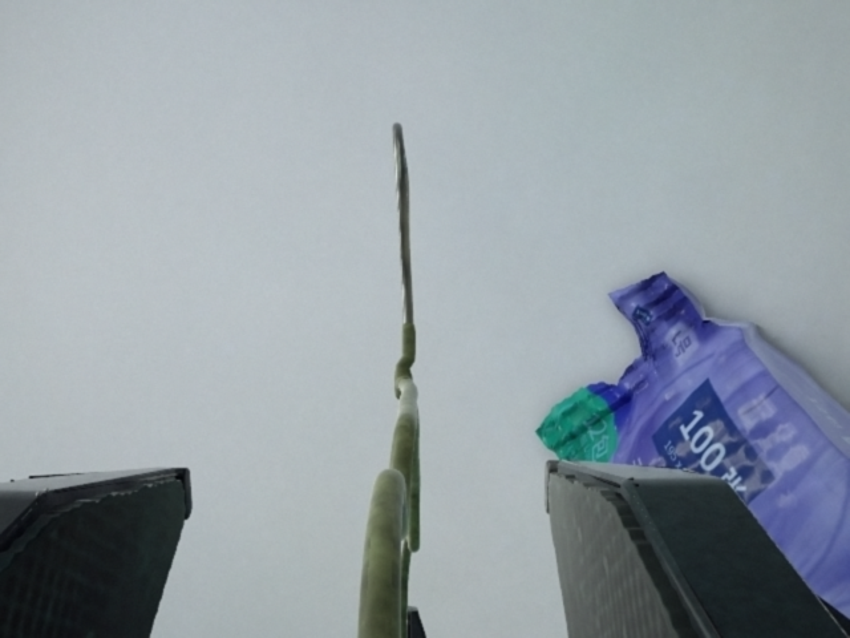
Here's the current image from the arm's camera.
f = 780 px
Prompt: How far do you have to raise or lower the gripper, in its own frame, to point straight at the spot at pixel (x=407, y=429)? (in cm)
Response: 1.4 down

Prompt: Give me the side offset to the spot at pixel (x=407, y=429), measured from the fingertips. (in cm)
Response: 0.3 to the right

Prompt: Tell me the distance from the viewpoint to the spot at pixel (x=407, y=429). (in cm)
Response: 14.4

